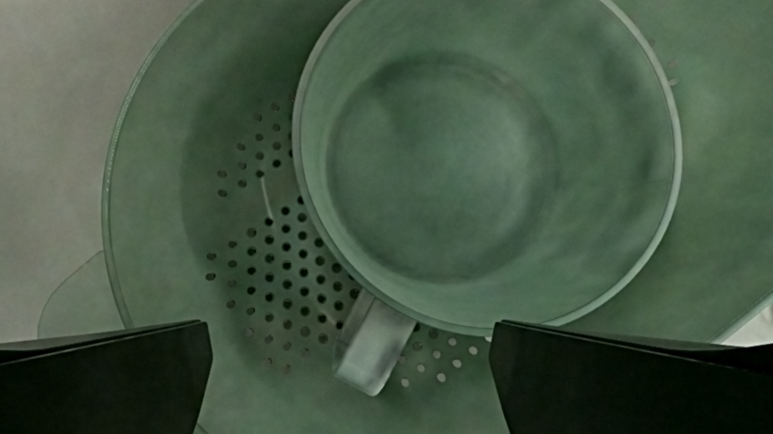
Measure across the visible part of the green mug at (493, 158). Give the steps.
Physical span ≈ 12.8 cm
Endpoints: (300, 194), (679, 124)
Apparent span = √((679 - 300)² + (194 - 124)²) = 385 px
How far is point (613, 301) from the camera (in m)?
0.226
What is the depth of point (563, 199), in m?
0.249
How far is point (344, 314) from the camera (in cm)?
25.7
